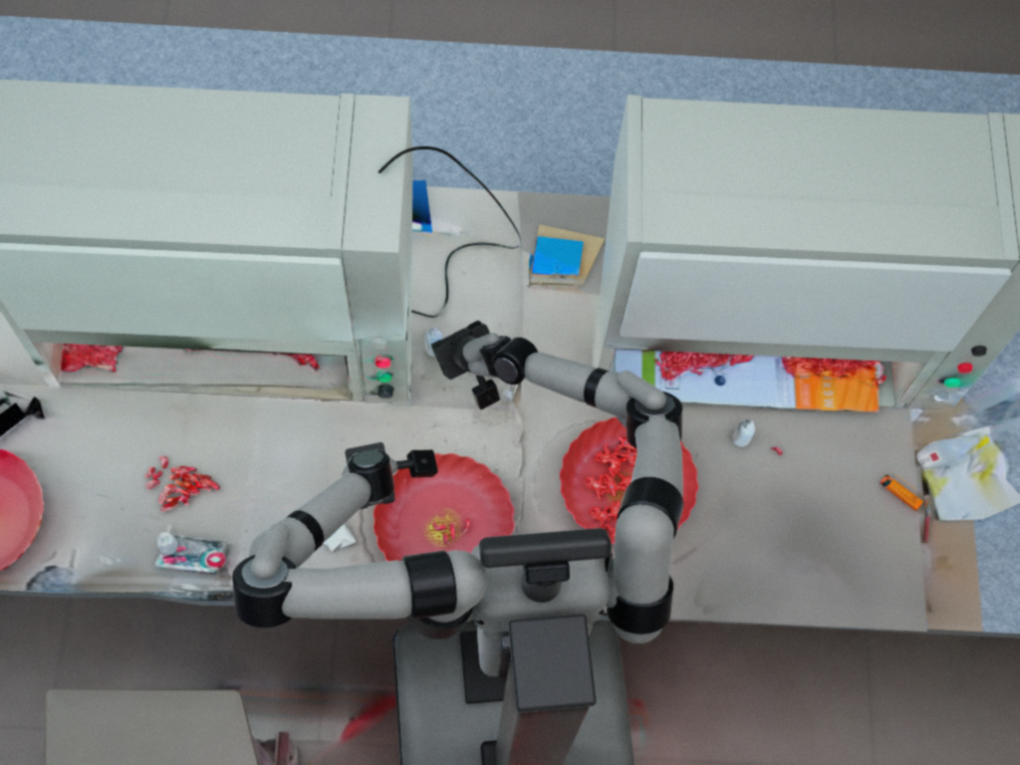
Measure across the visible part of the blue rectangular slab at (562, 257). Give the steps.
Real span ~ 8.9 cm
Endpoints: (535, 254), (580, 260)
Span in pixels = sqrt((580 - 535)**2 + (260 - 254)**2) = 45 px
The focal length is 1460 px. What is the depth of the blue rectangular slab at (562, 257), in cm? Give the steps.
Distance = focal length * real span / span in pixels = 1460 * 8.9 / 45 = 288.8 cm
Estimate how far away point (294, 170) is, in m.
2.228
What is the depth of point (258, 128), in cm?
225.4
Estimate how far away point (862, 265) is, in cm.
223.2
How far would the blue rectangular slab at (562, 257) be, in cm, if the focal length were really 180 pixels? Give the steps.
Distance = focal length * real span / span in pixels = 180 * 8.9 / 45 = 35.6 cm
